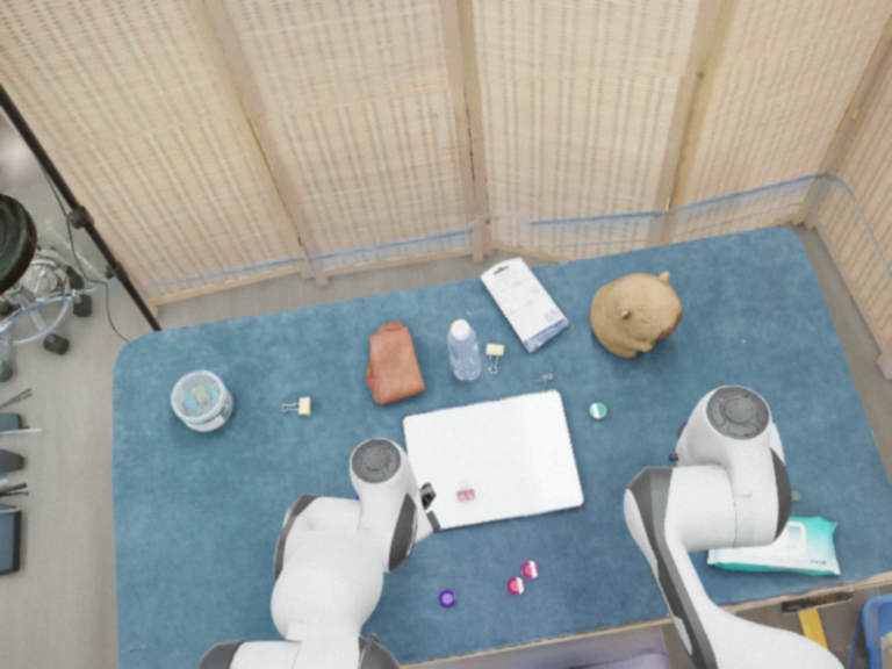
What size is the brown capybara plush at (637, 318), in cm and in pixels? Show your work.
Real span ~ 14.2 cm
Endpoints: (621, 277), (650, 349)
Apparent span = sqrt((650 - 621)**2 + (349 - 277)**2) = 78 px
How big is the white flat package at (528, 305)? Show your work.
Real span ~ 18.5 cm
Endpoints: (499, 262), (550, 338)
Apparent span = sqrt((550 - 499)**2 + (338 - 262)**2) = 92 px
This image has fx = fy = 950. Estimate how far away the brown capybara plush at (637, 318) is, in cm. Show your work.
Distance from the camera = focal length * real span / apparent span = 950 * 14.2 / 78 = 172.9 cm
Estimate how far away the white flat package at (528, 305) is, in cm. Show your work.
Distance from the camera = focal length * real span / apparent span = 950 * 18.5 / 92 = 191.0 cm
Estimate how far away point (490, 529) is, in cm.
168.0
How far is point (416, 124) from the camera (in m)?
2.19
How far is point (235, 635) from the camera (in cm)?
163.7
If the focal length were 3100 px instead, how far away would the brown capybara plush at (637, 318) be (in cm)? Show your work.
Distance from the camera = focal length * real span / apparent span = 3100 * 14.2 / 78 = 564.4 cm
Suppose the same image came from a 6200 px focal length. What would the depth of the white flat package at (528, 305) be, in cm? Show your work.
Distance from the camera = focal length * real span / apparent span = 6200 * 18.5 / 92 = 1246.7 cm
